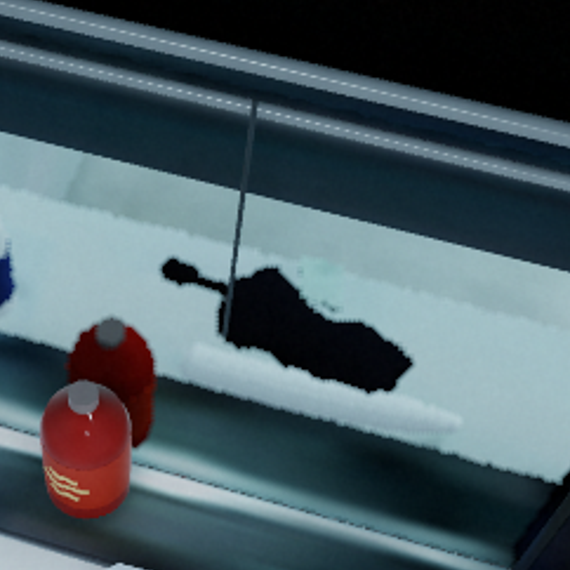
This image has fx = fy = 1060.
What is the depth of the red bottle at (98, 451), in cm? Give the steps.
Real size ≈ 9.7 cm
Edge pixels: (42, 451), (131, 451)
Size in the image = 131 - 42 = 89 px
Depth = focal length × real size / size in the image = 1060 × 9.7 / 89 = 115.5 cm
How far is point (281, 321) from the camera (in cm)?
98.3
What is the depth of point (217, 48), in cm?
64.3
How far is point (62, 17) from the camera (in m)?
0.655
